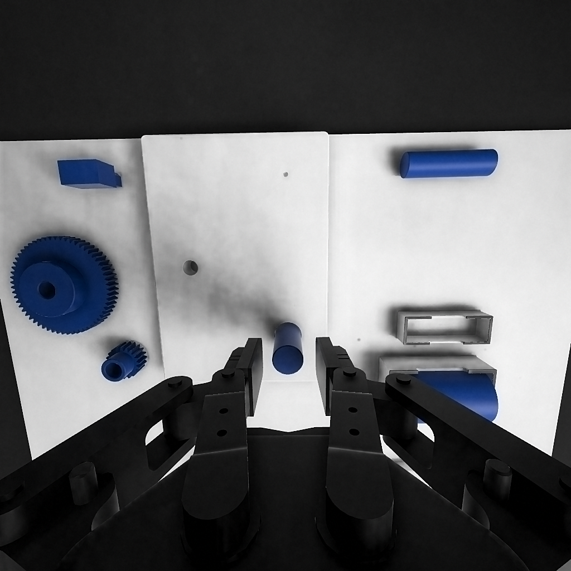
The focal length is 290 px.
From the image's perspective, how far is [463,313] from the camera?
0.609ft

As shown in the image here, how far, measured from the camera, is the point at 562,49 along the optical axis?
0.557 feet

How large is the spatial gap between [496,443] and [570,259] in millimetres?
180

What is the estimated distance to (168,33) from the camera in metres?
0.171

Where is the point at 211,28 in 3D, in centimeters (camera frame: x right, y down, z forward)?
(-4.3, -15.1, 17.0)

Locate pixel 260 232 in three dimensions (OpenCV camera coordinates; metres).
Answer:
(-0.015, -0.031, 0.171)

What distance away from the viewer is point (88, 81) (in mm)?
176

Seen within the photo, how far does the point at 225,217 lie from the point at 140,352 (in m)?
0.110

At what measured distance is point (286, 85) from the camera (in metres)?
0.175

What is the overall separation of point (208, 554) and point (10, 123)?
0.253m

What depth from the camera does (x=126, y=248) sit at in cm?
18.7

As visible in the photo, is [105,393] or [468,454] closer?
[468,454]

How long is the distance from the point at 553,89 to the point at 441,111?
0.067 meters

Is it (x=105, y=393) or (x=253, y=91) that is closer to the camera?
(x=253, y=91)

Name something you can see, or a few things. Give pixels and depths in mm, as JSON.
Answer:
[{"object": "large blue round gear", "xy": [42, 277], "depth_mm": 170}, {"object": "blue block", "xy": [86, 173], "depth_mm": 154}, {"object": "small blue gear", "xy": [122, 361], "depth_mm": 180}, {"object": "slim blue bar", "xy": [466, 164], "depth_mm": 162}, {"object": "blue cylinder", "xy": [286, 358], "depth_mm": 147}]

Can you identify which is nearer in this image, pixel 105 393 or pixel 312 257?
pixel 312 257

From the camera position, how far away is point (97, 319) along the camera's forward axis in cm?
18.6

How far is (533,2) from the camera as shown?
0.544 feet
